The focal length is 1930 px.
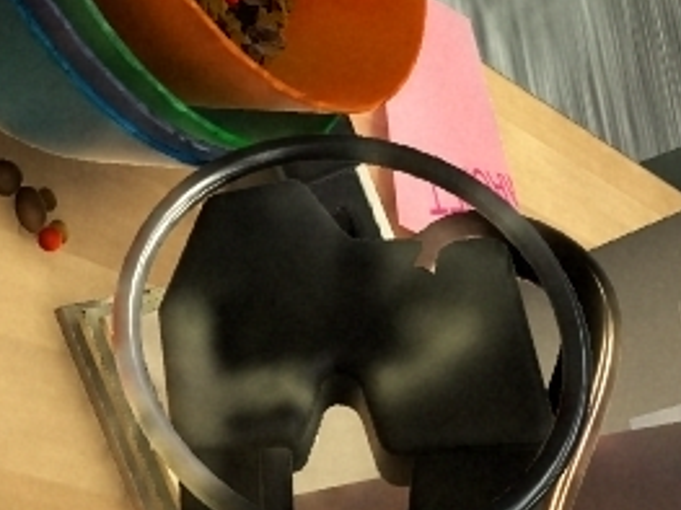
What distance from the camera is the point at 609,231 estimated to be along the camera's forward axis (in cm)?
66.6

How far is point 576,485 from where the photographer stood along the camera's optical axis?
3.90 inches

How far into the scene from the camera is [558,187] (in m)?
0.640

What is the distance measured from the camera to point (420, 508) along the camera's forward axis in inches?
3.89

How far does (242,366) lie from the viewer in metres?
0.102

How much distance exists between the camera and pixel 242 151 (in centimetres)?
10.7

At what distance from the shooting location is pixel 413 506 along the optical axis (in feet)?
0.325

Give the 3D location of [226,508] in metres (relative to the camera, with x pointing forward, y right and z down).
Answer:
(0.095, -0.006, 0.012)

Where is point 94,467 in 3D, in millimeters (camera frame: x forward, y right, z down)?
(399, -51, 44)

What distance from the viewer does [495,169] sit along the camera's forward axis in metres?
0.567
